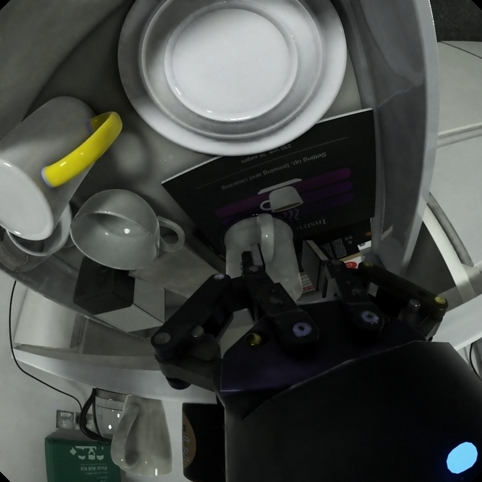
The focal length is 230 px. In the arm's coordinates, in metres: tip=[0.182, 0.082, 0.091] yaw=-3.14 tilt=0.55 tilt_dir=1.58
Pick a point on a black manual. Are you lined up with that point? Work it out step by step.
Black manual: at (344, 185)
Spot straight below the gripper: (266, 184)
Error right in the image ≈ 0.084 m
Error up in the image ≈ -0.002 m
Image right, in the arm's axes = (cos(yaw), sin(yaw)) = (cos(-3.14), sin(-3.14)) = (-1.000, -0.002)
Image up, in the arm's axes = (-sin(yaw), cos(yaw)) = (0.002, -1.000)
Move = error right × image right + error up × image up = 0.084 × (-1.000, -0.002) + (-0.002) × (0.002, -1.000) = (-0.084, 0.002) m
New position = tip + move = (0.182, 0.082) + (-0.084, 0.002) = (0.098, 0.084) m
Distance to move = √((-0.084)² + 0.002²) = 0.084 m
Lined up (within 0.02 m)? 0.084 ≥ 0.02, so no
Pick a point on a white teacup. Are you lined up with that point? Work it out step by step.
White teacup: at (105, 220)
Spot straight below the gripper: (266, 184)
Error right in the image ≈ -0.189 m
Error up in the image ≈ -0.031 m
Image right, in the arm's axes = (cos(yaw), sin(yaw)) = (cos(-3.14), sin(-3.14)) = (-1.000, -0.002)
Image up, in the arm's axes = (-sin(yaw), cos(yaw)) = (0.002, -1.000)
Move = error right × image right + error up × image up = -0.189 × (-1.000, -0.002) + (-0.031) × (0.002, -1.000) = (0.189, 0.031) m
New position = tip + move = (0.182, 0.082) + (0.189, 0.031) = (0.371, 0.113) m
Distance to move = √(0.189² + 0.031²) = 0.192 m
Lined up (within 0.02 m)? 0.192 ≥ 0.02, so no
